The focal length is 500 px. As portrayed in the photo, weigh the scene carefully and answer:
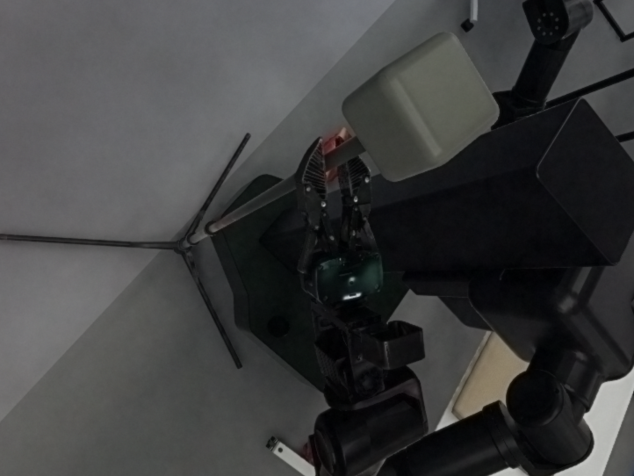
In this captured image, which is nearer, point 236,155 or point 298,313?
point 298,313

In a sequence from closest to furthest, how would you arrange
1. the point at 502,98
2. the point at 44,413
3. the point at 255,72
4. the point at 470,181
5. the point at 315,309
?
the point at 315,309 → the point at 470,181 → the point at 502,98 → the point at 44,413 → the point at 255,72

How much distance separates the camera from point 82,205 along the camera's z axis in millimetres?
1701

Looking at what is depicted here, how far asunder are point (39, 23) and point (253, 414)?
1.560 meters

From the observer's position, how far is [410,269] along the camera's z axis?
3.361ft

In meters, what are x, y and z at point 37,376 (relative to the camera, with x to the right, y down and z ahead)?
(-0.869, 0.427, 1.618)

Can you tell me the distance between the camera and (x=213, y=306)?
1855 mm

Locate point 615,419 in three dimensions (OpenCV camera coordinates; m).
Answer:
(0.924, 0.559, 1.536)

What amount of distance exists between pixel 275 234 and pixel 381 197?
0.582m

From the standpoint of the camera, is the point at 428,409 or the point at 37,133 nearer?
the point at 37,133

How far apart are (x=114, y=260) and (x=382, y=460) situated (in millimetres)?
1383

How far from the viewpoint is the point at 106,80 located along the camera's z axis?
1.758 metres

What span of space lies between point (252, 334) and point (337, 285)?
113.5 centimetres

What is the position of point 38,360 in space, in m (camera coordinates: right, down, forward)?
(-0.870, 0.380, 1.622)

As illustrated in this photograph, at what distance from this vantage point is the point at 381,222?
3.083ft

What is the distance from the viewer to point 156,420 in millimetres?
1750

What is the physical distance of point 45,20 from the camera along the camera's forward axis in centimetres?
169.1

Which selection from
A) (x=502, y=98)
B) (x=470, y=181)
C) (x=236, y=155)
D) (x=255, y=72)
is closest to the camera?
(x=470, y=181)

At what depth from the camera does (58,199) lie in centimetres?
167.3

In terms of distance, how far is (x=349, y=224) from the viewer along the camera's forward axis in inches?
21.40

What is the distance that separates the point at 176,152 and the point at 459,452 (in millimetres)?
1457

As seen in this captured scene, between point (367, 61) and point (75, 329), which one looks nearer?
point (75, 329)

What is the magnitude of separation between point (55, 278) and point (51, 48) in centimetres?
77.9
